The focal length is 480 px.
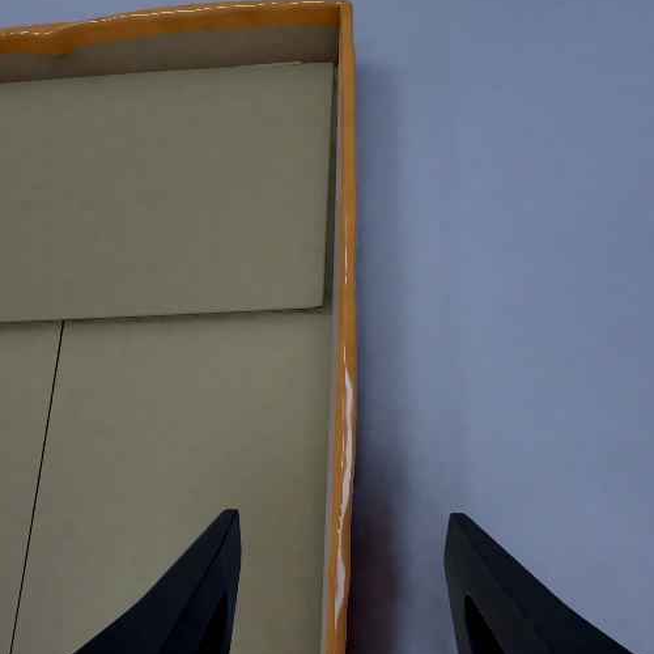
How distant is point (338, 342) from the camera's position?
6.63 inches

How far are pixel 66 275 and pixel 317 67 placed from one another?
14.3 cm

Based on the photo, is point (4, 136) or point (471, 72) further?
point (4, 136)

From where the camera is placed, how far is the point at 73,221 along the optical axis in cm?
21.4

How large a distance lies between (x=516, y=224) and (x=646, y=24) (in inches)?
4.06

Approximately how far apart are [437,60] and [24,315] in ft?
0.696

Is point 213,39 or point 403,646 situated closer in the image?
point 403,646

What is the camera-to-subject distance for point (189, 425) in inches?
7.65

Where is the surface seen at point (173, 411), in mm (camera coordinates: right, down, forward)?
(-63, 35, 197)

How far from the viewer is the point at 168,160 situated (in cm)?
21.4

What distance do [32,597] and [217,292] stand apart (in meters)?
0.141

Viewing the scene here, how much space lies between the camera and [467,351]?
0.607ft

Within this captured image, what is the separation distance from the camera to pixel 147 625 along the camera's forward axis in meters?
0.061

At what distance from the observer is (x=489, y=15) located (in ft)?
0.700

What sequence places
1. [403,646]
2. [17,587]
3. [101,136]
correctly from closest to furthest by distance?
[403,646] → [17,587] → [101,136]

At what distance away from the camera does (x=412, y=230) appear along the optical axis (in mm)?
198

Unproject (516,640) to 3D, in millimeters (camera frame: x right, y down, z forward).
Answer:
(26, 44, 67)

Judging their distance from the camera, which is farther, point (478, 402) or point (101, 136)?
point (101, 136)

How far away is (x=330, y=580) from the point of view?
146 mm

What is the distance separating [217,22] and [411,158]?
10.0 cm

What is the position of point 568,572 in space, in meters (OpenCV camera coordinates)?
(0.082, 0.083, 0.164)

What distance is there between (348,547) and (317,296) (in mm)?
90

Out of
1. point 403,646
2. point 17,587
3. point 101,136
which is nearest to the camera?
point 403,646
